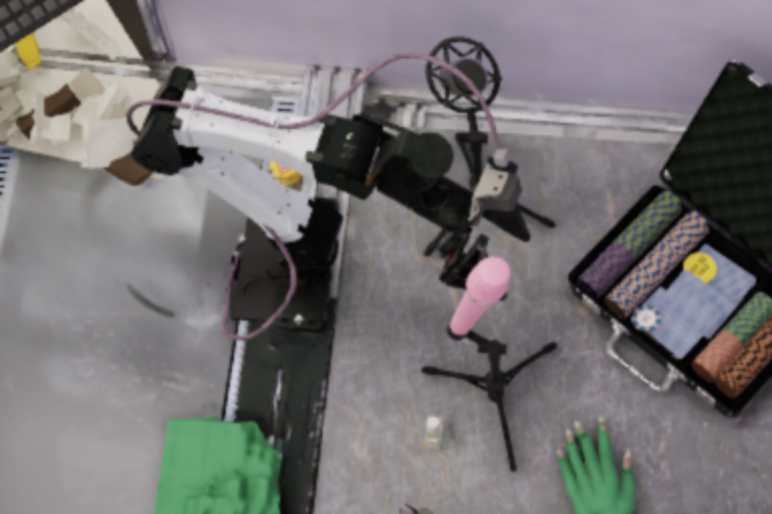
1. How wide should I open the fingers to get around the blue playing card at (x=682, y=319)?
about 6 centimetres
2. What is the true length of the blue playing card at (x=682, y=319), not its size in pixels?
about 9 centimetres
